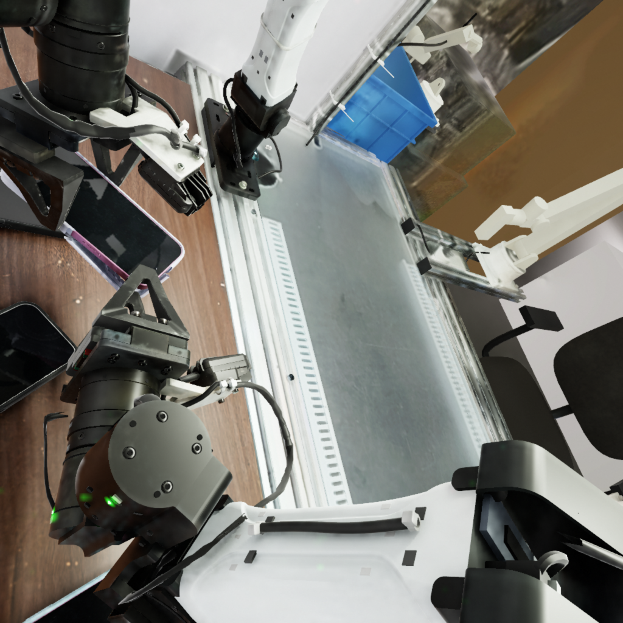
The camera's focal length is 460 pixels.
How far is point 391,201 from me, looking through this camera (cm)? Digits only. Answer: 109.8
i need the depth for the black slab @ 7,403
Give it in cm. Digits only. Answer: 38.1
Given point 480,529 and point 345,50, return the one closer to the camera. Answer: point 480,529
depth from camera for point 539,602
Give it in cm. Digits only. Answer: 14.7
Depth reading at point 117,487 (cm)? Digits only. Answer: 22.0
